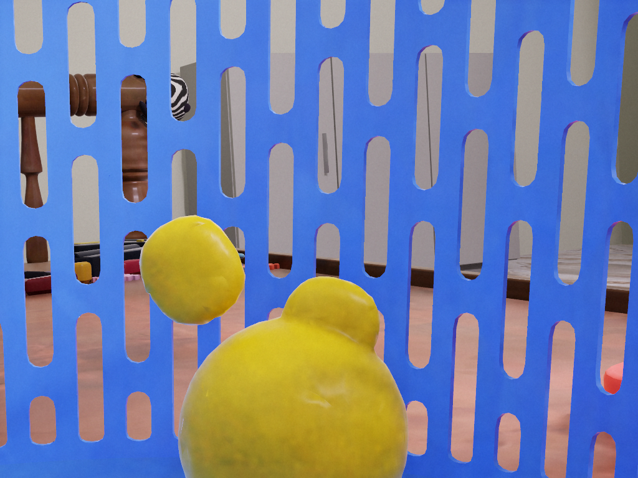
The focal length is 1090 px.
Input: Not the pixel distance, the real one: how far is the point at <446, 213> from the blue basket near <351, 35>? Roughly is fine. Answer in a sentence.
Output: The 3D distance between the point at <446, 213> and the blue basket near <351, 35> comes to 7 centimetres.
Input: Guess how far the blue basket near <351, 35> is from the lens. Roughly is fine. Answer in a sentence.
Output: The depth at the blue basket near <351, 35> is 35 centimetres.
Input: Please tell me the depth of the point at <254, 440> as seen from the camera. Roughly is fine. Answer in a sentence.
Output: The depth of the point at <254, 440> is 24 centimetres.
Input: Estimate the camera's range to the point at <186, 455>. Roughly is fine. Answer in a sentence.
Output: In camera coordinates, the point at <186, 455> has a depth of 26 centimetres.
